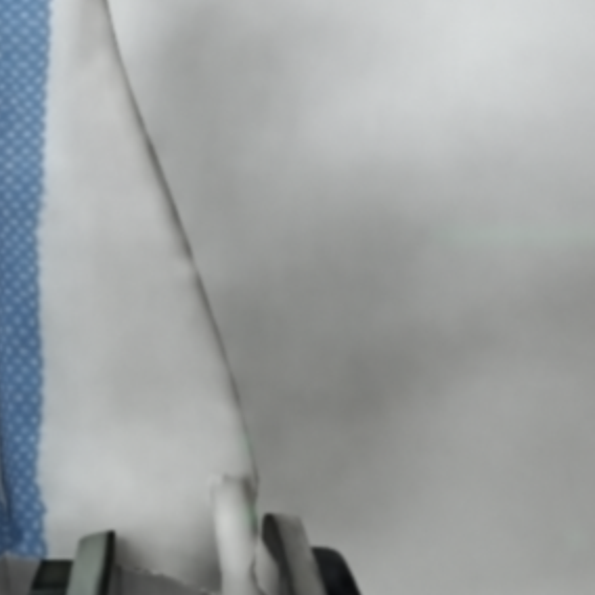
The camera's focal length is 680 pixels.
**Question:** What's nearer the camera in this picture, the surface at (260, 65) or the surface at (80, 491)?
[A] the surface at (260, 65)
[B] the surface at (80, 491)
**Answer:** B

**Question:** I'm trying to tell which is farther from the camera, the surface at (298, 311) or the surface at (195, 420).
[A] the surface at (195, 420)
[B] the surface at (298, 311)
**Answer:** B

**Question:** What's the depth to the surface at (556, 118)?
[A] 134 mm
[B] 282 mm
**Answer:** B

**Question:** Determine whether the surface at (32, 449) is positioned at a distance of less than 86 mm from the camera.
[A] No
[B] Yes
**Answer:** A

